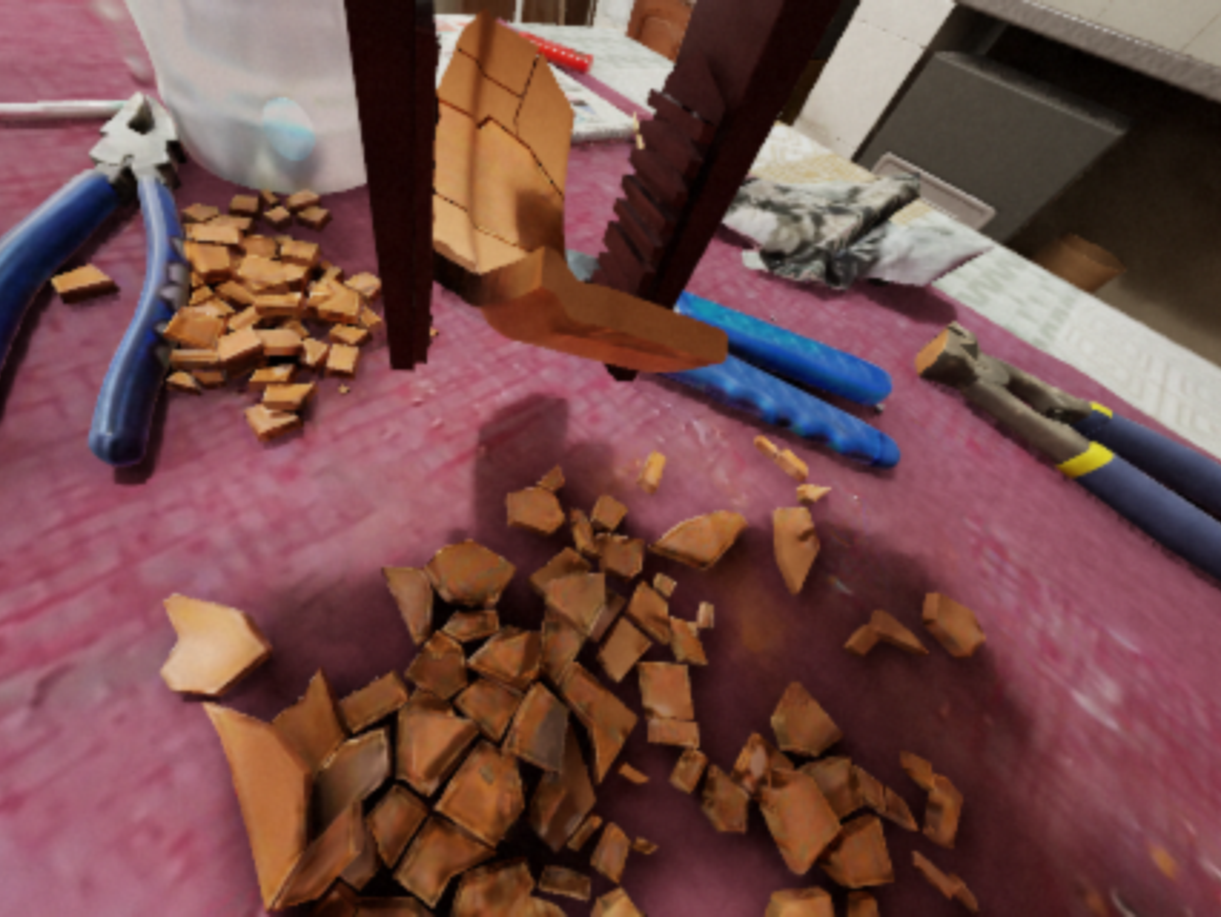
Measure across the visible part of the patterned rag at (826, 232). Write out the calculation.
Real size ~ 13.8 cm
Edge pixels: (736, 234), (962, 230)
Size in the image = sqrt((962 - 736)**2 + (234 - 230)**2) = 226 px
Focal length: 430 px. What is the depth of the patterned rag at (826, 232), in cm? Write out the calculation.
Distance = focal length * real size / size in the image = 430 * 13.8 / 226 = 26.3 cm
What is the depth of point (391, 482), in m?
0.14
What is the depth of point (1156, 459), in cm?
21.2
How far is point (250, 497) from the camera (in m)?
0.12
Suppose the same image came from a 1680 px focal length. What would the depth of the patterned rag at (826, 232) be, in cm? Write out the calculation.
Distance = focal length * real size / size in the image = 1680 * 13.8 / 226 = 102.6 cm
